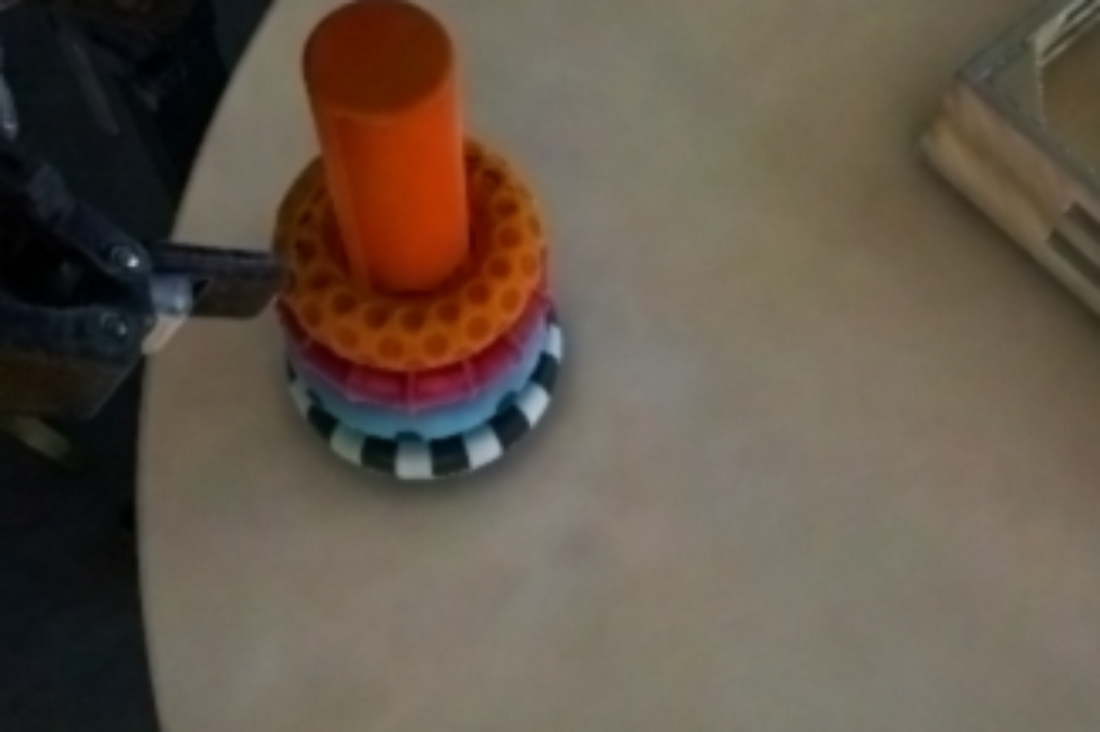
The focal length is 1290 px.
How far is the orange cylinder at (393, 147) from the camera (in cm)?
35.3
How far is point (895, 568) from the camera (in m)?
0.48
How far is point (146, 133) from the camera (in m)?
1.07
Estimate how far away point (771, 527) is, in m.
0.49
